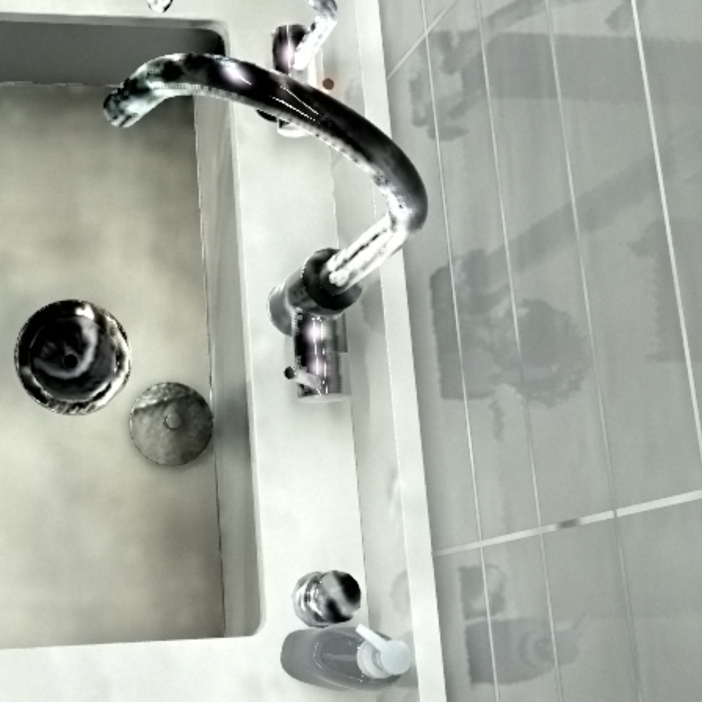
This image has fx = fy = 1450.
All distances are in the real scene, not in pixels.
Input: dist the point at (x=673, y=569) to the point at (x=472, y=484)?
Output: 27.6 cm.
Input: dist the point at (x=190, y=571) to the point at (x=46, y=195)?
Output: 39.5 cm.
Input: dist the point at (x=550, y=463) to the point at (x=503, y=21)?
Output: 31.0 cm.
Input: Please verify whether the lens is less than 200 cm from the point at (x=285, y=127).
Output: Yes.
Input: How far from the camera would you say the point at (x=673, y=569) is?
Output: 83.4 cm.
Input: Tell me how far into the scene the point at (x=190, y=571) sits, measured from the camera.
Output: 138.4 cm.
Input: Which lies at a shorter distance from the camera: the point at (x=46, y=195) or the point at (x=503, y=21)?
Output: The point at (x=503, y=21).
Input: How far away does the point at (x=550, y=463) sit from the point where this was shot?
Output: 97.3 cm.
